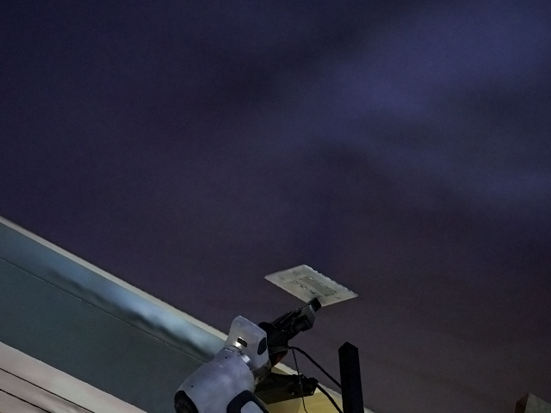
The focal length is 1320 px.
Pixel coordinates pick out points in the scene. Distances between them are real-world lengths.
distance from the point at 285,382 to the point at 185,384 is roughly 0.18 m
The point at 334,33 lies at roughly 1.65 m from the camera.
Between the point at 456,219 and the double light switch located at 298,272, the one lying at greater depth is the double light switch located at 298,272.
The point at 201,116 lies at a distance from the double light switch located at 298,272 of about 0.50 m.
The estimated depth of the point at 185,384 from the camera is 2.22 m.
